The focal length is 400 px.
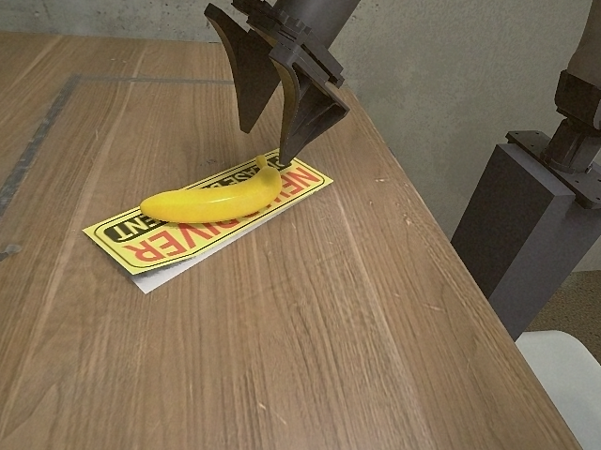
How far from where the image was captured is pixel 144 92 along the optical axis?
0.651m

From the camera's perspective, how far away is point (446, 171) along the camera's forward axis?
1229 mm

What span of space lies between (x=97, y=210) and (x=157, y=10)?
1.939ft

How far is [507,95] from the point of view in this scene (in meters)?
1.091

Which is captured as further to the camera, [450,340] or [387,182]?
[387,182]

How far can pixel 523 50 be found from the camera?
1.014m

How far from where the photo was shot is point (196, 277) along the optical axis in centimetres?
36.6

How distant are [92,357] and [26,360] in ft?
0.147

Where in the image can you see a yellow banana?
[254,188]

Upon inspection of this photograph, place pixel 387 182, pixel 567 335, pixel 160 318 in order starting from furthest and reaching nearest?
pixel 567 335 → pixel 387 182 → pixel 160 318

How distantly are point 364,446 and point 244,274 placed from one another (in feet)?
0.580

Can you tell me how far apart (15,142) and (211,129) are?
24.5 centimetres

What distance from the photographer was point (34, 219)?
1.317 ft

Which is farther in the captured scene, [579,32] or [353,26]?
[579,32]

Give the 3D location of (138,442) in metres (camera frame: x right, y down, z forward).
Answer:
(-0.105, 0.141, 0.257)

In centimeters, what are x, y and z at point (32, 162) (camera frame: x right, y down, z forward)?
(-31.9, -7.4, 47.4)

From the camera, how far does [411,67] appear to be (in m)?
0.995

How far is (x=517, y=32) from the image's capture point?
3.219ft
